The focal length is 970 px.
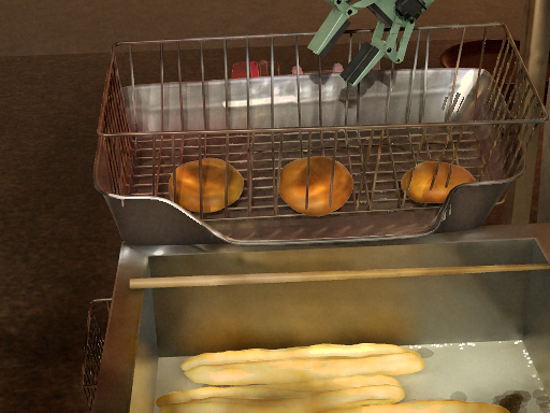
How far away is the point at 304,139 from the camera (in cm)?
130.0

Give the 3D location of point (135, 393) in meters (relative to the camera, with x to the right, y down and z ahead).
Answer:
(-0.133, 0.178, 0.924)

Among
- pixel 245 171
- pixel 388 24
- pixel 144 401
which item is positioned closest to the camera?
pixel 144 401

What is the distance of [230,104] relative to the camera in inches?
51.37

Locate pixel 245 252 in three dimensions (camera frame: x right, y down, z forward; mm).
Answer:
(-34, 52, 1108)

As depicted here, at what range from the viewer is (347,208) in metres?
1.18

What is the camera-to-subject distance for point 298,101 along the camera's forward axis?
1.25m

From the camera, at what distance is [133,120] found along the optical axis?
4.257 ft

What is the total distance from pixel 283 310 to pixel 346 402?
13.7 cm

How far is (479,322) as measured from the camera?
1171 millimetres

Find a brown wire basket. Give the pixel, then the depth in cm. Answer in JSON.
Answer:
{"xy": [106, 94], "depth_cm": 109.5}

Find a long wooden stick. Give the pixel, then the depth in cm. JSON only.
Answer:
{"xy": [385, 272], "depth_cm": 105.0}

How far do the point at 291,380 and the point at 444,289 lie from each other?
0.21m

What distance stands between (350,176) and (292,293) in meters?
0.15

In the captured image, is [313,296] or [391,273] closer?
[391,273]

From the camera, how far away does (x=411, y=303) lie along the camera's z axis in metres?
1.15

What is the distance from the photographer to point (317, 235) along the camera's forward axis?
1.14 metres

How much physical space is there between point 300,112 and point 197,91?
0.483 ft

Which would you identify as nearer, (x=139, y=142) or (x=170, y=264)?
(x=170, y=264)
